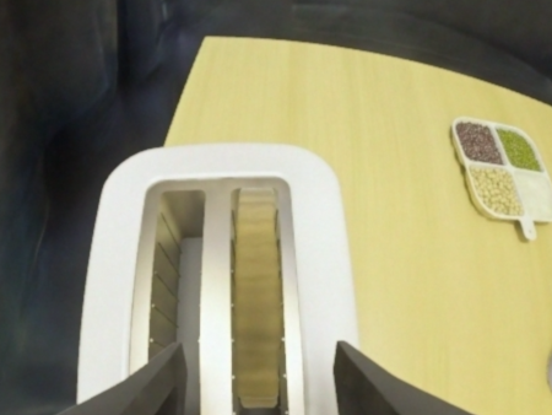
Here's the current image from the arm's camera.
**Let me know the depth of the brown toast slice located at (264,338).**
about 10.3 cm

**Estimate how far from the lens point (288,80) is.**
about 48.1 cm

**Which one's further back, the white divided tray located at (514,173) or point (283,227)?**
the white divided tray located at (514,173)

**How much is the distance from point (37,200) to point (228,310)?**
about 51.1 cm

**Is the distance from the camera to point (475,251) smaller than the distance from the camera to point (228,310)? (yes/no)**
no

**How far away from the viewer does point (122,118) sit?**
about 65.0 cm

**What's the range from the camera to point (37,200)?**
about 49.6 cm

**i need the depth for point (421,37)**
about 70.3 cm

